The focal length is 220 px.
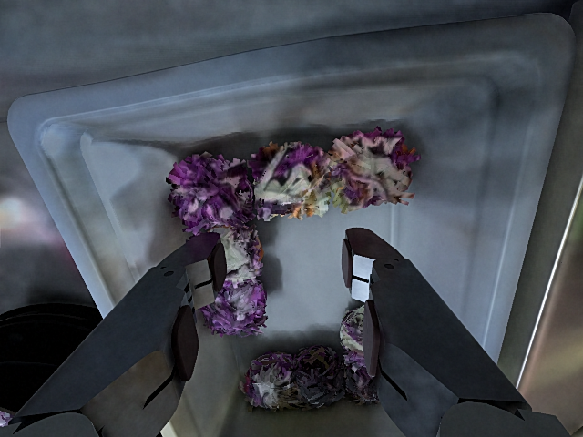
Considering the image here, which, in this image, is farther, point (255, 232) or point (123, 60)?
point (255, 232)

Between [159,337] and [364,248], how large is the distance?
0.12m

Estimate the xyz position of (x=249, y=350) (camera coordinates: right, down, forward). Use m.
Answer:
(-0.061, 0.188, 0.317)

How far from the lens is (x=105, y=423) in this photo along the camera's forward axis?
6.7cm

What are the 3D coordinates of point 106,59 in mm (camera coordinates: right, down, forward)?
(-92, -79, 110)

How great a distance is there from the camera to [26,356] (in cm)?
31.6

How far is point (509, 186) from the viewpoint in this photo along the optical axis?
0.13 metres

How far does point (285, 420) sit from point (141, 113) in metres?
0.36

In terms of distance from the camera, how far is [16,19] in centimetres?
7.4

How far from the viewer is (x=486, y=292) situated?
0.500 ft

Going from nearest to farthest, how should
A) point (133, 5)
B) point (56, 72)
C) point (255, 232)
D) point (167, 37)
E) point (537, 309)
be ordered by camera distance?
point (133, 5) → point (167, 37) → point (56, 72) → point (537, 309) → point (255, 232)

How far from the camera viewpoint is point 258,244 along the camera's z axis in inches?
8.82

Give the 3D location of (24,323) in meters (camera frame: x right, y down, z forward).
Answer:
(-0.336, 0.132, 0.279)

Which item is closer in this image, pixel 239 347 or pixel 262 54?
pixel 262 54

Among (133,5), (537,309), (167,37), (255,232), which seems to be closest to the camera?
(133,5)

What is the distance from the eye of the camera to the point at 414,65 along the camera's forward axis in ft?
0.36

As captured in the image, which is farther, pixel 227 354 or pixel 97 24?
pixel 227 354

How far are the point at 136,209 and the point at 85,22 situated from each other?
12.5 cm

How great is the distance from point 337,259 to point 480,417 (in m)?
0.21

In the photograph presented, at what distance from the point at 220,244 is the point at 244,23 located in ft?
0.42

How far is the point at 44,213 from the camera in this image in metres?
0.25

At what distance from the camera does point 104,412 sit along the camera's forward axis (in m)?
0.07

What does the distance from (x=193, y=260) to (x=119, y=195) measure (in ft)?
0.27
